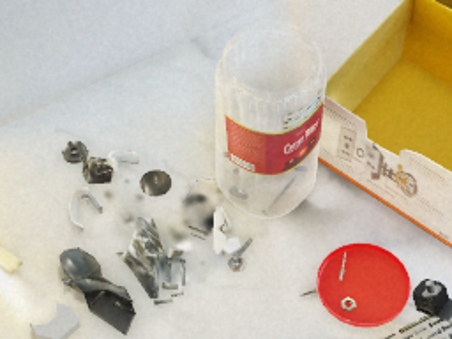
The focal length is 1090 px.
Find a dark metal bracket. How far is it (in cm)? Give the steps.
Position in the image: (113, 311)
Opposite edges: (60, 254), (132, 322)
Size in pixels = √((132 - 60)² + (322 - 254)²) = 99 px
Real size ≈ 11.5 cm
Depth = focal length × real size / size in pixels = 1090 × 11.5 / 99 = 126.6 cm
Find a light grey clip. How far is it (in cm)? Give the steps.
Position in the image: (60, 332)
Opposite edges: (38, 338), (74, 312)
Size in pixels = √((74 - 38)² + (338 - 312)²) = 44 px
Real size ≈ 4.6 cm
Depth = focal length × real size / size in pixels = 1090 × 4.6 / 44 = 114.0 cm
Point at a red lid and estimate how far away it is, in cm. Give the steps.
Position in the image: (373, 285)
Opposite edges: (317, 286), (411, 286)
Size in pixels = 411 - 317 = 94 px
Real size ≈ 10.5 cm
Depth = focal length × real size / size in pixels = 1090 × 10.5 / 94 = 121.8 cm
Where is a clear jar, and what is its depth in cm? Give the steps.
Position in the image: (249, 154)
Opposite edges: (215, 119), (323, 119)
Size in pixels = 323 - 215 = 108 px
Real size ≈ 11.7 cm
Depth = focal length × real size / size in pixels = 1090 × 11.7 / 108 = 118.1 cm
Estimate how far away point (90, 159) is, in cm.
132.4
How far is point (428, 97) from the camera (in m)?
1.399
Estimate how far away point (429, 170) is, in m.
1.195
